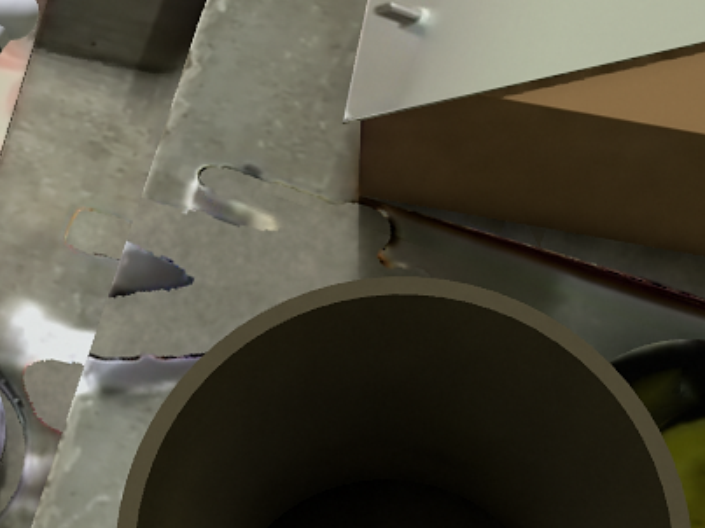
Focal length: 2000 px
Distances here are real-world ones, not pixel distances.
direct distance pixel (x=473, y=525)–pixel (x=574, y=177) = 4.9 inches.
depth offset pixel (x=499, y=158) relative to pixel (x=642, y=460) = 5.8 inches.
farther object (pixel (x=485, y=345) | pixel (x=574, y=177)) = Pixel (x=574, y=177).
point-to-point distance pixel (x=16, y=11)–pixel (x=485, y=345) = 7.6 inches.
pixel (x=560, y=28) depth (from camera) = 25.2 inches.
